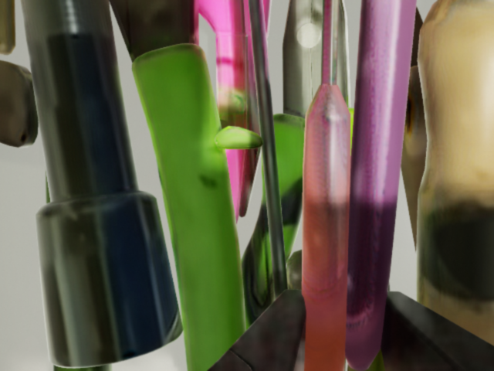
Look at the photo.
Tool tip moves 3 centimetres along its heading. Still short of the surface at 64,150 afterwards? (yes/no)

no

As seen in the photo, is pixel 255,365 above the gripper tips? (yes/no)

No.

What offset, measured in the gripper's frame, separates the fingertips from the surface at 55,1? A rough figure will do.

The fingertips will meet the surface at 55,1 after a gripper-frame move of 7 centimetres left, 7 centimetres up and 2 centimetres forward.

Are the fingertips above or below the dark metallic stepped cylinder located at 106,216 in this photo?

The fingertips appear below the dark metallic stepped cylinder located at 106,216 in the photo.

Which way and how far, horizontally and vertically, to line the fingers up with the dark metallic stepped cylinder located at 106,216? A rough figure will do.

In the wrist camera view, aligning the jaws with the dark metallic stepped cylinder located at 106,216 takes a move of 5 centimetres left and 2 centimetres up.

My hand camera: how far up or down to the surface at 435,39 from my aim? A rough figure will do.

Relative to where the jaws point in the wrist view, the surface at 435,39 is 6 centimetres up.

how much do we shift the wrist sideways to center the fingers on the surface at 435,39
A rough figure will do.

The left-right offset of the surface at 435,39 with respect to the end effector is 2 centimetres right.

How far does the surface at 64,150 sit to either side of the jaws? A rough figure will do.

The TCP must translate sideways to align with the surface at 64,150, by 6 centimetres left.

